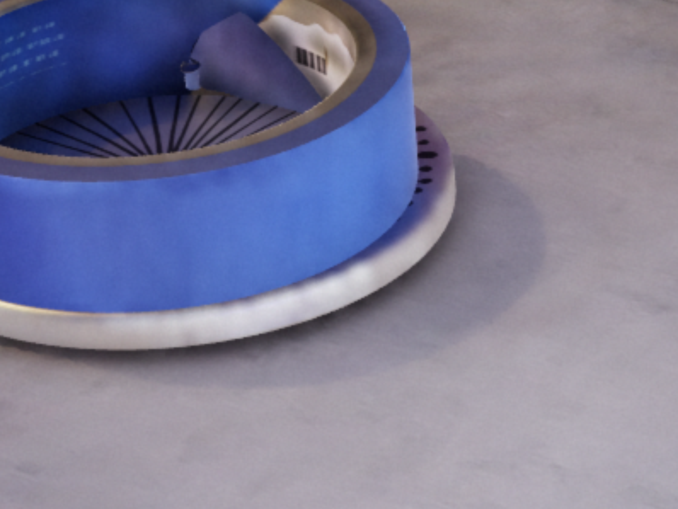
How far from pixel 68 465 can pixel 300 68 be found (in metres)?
0.11

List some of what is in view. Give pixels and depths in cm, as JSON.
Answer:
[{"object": "white disc", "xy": [396, 249], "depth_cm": 49.5}]

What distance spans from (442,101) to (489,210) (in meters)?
0.05

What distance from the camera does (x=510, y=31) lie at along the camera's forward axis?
1.936ft

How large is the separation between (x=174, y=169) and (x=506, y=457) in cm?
7.3

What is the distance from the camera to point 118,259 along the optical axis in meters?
0.47

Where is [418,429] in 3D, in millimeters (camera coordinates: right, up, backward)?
(13, -28, -457)

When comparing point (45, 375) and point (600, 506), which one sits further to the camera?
point (45, 375)

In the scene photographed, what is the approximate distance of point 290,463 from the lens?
0.45 metres

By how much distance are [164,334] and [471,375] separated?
0.170ft

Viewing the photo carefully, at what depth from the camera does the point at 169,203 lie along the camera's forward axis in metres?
0.47

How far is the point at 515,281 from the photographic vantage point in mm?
498

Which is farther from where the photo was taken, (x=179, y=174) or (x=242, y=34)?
(x=242, y=34)

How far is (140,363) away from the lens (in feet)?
1.58

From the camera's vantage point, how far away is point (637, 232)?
1.676ft

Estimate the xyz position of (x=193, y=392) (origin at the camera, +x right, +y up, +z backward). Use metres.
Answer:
(-0.024, -0.023, -0.472)

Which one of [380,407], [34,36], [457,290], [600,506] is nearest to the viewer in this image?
[600,506]

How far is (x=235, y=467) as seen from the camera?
451 mm
